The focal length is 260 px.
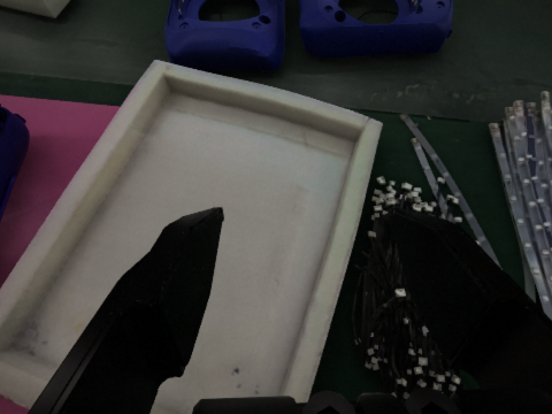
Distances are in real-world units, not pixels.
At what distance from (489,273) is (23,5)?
67.8 cm

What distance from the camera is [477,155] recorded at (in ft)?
1.04

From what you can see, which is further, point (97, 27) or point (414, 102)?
point (97, 27)

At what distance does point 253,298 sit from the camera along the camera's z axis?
0.26 metres

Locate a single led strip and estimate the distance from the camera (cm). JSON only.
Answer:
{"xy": [447, 177], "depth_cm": 30.5}

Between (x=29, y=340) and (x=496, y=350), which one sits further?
(x=29, y=340)

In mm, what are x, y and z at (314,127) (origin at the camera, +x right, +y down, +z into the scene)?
(49, -99, 319)

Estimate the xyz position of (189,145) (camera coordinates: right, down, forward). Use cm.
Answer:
(-10.1, -7.3, 32.1)

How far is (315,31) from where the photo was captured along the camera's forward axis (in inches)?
14.47

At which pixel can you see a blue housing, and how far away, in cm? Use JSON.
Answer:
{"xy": [204, 47], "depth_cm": 35.8}

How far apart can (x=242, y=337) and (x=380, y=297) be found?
0.452 feet

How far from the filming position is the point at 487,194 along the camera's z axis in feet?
0.97

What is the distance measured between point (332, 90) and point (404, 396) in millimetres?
379

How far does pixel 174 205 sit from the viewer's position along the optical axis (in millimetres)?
296

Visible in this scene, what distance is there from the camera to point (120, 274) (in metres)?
0.27

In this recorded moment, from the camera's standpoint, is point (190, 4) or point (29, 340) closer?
point (29, 340)

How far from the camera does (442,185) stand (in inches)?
12.01

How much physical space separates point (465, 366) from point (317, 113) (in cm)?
27.9

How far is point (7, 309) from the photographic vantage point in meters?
0.24
